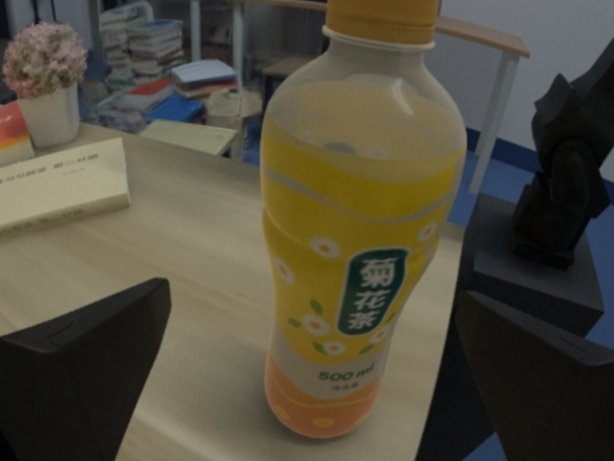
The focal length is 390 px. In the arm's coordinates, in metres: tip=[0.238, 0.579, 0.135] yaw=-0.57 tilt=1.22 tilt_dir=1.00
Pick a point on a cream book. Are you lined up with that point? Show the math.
Cream book: at (102, 184)
Where the gripper would land if lowered straight down: (297, 451)
Offset right in the image ≈ -0.200 m
Offset up in the image ≈ 0.231 m
Image right, in the arm's axes = (cos(yaw), sin(yaw)) = (cos(-0.57), sin(-0.57)) = (0.842, -0.540)
Image up, in the arm's axes = (-sin(yaw), cos(yaw)) = (0.540, 0.842)
Move = offset right × image right + offset up × image up = -0.200 × (0.842, -0.540) + 0.231 × (0.540, 0.842) = (-0.044, 0.303) m
Goal = tip + move = (0.238, 0.579) + (-0.044, 0.303) = (0.194, 0.882) m
Distance to move = √((-0.044)² + 0.303²) = 0.306 m
Lined up (within 0.02 m)? 0.306 ≥ 0.02, so no
